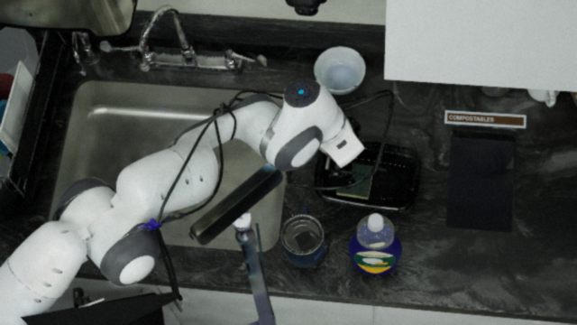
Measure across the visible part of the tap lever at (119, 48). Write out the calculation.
Physical size ≈ 7.3 cm
Edges: (100, 45), (130, 50)
Size in the image = √((130 - 100)² + (50 - 45)²) = 30 px
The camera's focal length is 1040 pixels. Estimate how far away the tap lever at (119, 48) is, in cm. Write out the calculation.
Distance = focal length · physical size / size in the image = 1040 · 7.3 / 30 = 253.1 cm
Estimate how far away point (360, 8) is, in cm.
230.0
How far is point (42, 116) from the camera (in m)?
2.357
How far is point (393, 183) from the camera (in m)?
2.304
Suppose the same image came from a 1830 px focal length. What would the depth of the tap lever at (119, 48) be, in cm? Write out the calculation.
Distance = focal length · physical size / size in the image = 1830 · 7.3 / 30 = 445.3 cm
